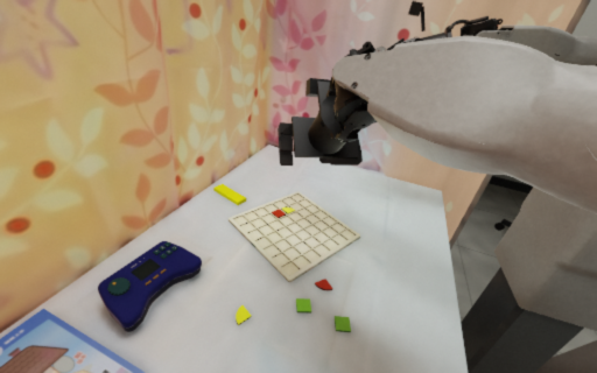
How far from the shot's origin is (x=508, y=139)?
0.204 meters

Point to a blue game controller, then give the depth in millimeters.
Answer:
[177,266], 484 millimeters

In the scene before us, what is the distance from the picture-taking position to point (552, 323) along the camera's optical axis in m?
0.547

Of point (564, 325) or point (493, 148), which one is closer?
point (493, 148)

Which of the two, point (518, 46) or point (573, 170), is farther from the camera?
point (518, 46)

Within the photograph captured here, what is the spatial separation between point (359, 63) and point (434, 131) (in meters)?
0.105

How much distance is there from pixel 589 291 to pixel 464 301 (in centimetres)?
117.1

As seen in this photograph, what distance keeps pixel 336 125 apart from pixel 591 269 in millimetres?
466

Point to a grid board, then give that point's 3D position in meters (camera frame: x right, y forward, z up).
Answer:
(313,245), at (0.032, 0.617, -0.128)

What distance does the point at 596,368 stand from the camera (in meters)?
0.625

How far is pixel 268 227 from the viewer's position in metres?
0.646

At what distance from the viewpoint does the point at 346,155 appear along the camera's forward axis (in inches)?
17.18

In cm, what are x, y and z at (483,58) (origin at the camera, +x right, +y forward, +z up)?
(14.1, 21.8, 9.8)

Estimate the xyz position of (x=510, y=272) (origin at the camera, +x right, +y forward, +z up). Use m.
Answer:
(0.431, 0.579, -0.175)

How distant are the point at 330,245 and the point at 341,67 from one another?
417 millimetres

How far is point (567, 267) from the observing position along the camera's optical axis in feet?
1.503

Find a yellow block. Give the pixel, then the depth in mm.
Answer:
[233, 197], 717 mm

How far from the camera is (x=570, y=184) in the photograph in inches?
7.56

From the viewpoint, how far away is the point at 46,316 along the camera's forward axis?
1.283 ft

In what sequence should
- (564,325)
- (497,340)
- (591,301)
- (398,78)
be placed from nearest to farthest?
(398,78)
(591,301)
(564,325)
(497,340)
